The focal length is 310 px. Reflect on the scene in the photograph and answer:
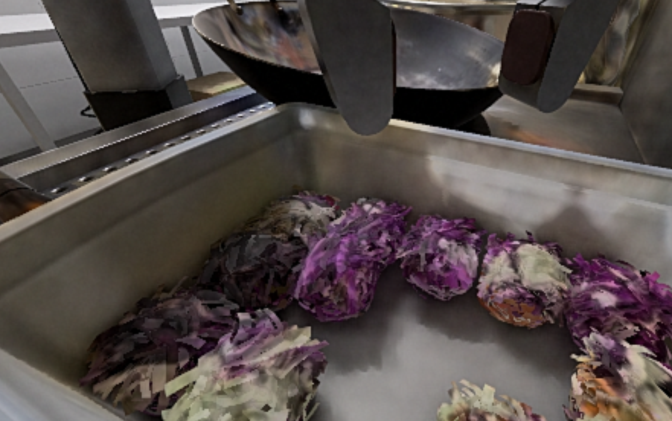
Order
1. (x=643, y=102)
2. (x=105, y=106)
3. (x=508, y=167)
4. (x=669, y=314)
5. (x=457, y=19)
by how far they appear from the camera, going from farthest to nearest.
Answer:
(x=457, y=19) > (x=105, y=106) > (x=643, y=102) > (x=508, y=167) > (x=669, y=314)

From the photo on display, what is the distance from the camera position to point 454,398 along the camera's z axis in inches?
5.96

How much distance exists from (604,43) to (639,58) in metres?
0.165

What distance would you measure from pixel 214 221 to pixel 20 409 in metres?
0.163

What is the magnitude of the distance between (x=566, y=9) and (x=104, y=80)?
0.785 meters

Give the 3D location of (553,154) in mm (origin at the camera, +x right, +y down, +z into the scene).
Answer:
(172, -43, 214)

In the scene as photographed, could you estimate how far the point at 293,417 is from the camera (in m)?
0.168

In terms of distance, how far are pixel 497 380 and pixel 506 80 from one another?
0.188 m

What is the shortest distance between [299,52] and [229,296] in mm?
515

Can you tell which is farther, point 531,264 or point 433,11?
point 433,11

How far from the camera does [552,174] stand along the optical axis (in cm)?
21.9

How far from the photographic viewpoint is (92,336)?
21.0 cm

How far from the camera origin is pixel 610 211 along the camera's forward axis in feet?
0.663

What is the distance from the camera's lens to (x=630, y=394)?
0.429ft

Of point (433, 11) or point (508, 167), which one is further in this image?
point (433, 11)

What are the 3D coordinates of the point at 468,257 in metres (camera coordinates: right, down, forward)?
(0.104, 0.036, 0.222)

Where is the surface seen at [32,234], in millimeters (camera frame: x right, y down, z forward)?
(-146, 12, 190)

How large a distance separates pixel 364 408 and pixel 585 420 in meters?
0.122

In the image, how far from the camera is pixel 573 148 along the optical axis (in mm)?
445

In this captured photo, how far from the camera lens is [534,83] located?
0.135 meters

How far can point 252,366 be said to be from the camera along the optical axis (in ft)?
0.571

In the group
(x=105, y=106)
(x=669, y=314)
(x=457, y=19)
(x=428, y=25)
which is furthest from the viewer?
(x=457, y=19)
